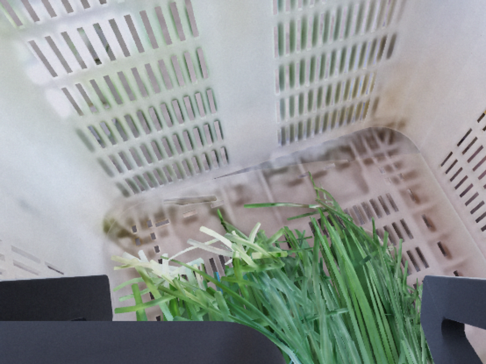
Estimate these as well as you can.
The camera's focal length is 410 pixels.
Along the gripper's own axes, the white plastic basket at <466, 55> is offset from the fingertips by 0.184 m right, 0.100 m up and 0.320 m forward.
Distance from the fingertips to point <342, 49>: 0.351 m.
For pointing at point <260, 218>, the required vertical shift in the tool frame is down.
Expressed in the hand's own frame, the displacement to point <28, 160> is 0.205 m left, 0.009 m up and 0.236 m forward.
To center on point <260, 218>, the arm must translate left.
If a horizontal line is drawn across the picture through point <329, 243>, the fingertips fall below it.
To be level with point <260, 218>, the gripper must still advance 0.371 m.
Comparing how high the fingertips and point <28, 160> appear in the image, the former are lower.
